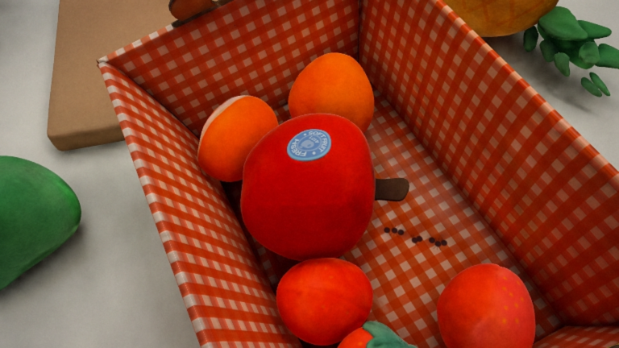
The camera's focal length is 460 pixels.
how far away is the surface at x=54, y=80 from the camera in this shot Around 35.4 cm.
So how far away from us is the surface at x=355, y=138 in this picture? Around 23.9 cm.
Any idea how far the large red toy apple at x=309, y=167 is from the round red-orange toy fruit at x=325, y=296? Around 6.3 cm.
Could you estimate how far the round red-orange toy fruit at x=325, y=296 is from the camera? Around 22.2 cm.
